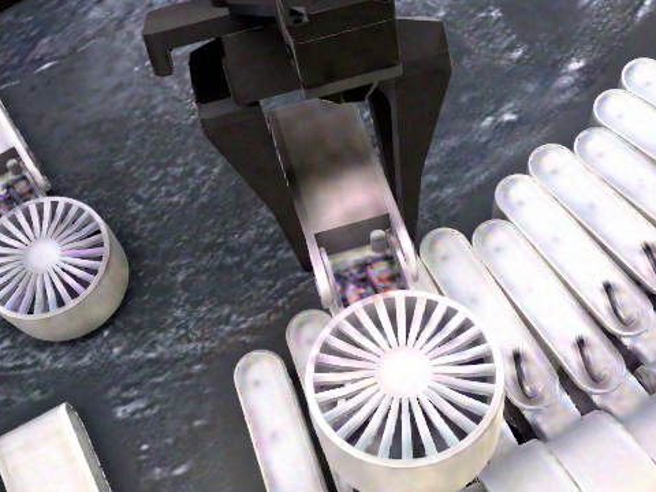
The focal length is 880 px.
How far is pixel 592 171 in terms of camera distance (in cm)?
43.2

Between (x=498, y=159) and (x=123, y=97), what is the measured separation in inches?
8.43

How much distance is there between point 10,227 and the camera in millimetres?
446

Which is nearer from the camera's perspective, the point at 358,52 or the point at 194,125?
the point at 358,52

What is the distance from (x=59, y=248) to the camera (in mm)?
437

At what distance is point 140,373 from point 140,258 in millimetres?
62

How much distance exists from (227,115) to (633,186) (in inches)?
9.27

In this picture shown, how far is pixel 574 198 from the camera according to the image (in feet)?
1.40

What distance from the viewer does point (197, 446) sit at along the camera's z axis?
1.430 feet

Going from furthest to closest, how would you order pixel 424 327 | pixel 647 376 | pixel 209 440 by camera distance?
pixel 209 440
pixel 647 376
pixel 424 327

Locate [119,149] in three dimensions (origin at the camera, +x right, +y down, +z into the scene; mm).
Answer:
(-116, -54, 495)

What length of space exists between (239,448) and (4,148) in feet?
0.65

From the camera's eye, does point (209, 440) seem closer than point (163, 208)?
Yes

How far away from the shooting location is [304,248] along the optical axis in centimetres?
32.2

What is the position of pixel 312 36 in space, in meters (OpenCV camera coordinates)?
(-0.004, -0.048, 0.203)

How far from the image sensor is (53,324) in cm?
43.0

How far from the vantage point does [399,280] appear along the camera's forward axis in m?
0.33

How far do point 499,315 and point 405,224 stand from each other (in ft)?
0.34

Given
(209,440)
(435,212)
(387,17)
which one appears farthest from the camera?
(435,212)

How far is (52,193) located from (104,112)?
0.06 metres

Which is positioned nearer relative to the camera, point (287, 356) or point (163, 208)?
point (287, 356)

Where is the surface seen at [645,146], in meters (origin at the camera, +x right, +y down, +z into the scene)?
(0.159, -0.049, 0.435)

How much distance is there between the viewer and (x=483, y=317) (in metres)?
0.41
